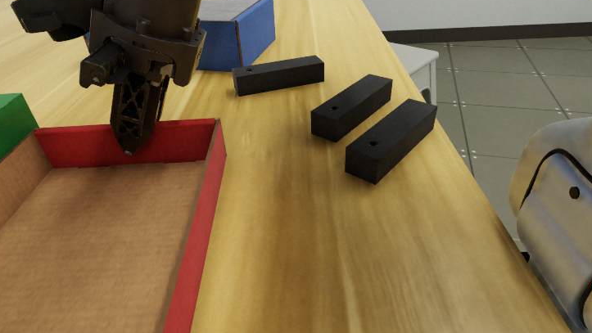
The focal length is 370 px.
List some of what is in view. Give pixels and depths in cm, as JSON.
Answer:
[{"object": "block", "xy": [343, 116], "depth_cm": 30.2}]

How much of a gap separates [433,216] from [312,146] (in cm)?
11.3

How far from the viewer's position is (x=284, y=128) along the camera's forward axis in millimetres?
333

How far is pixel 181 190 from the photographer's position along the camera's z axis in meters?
0.26

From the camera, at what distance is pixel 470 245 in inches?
8.45

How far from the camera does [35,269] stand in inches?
8.25

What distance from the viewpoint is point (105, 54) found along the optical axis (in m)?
0.20

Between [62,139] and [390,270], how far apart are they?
0.25 m

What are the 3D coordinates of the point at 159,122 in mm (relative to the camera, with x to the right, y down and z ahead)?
(-102, -33, 276)

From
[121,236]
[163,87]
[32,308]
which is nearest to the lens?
[32,308]

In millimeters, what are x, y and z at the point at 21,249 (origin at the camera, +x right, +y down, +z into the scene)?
(-165, 50, 223)

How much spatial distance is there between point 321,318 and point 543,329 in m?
0.10

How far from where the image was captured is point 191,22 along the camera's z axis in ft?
0.74

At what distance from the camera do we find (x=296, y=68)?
15.43 inches

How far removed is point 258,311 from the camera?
18.6 cm

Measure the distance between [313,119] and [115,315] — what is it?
0.20 meters

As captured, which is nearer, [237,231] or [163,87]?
[237,231]

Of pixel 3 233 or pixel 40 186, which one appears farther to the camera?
pixel 40 186
